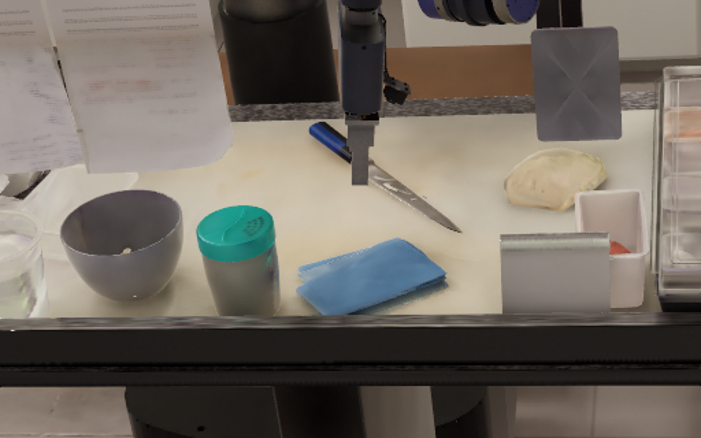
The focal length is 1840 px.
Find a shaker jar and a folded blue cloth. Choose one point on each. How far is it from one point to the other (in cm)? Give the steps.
Shaker jar: at (230, 293), depth ≈ 203.5 cm
Folded blue cloth: at (332, 281), depth ≈ 210.3 cm
Gap across the image ≈ 11.2 cm
Depth gap = 210.3 - 203.5 = 6.8 cm
Total distance = √(gap across the image² + depth gap²) = √(11.2² + 6.8²) = 13.1 cm
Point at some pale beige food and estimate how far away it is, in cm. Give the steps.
Location: (536, 173)
Opposite edges: (505, 179), (604, 179)
Size in the image = 604 - 505 = 99 px
Real size ≈ 12.2 cm
Distance = focal length × real size / size in the image = 1840 × 12.2 / 99 = 226.7 cm
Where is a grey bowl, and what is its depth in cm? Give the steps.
Location: (155, 222)
Opposite edges: (62, 245), (183, 245)
Size in the image = 183 - 62 = 121 px
Real size ≈ 13.7 cm
Distance = focal length × real size / size in the image = 1840 × 13.7 / 121 = 208.3 cm
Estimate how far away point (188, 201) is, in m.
2.319
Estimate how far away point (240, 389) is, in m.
2.862
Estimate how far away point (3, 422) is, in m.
3.537
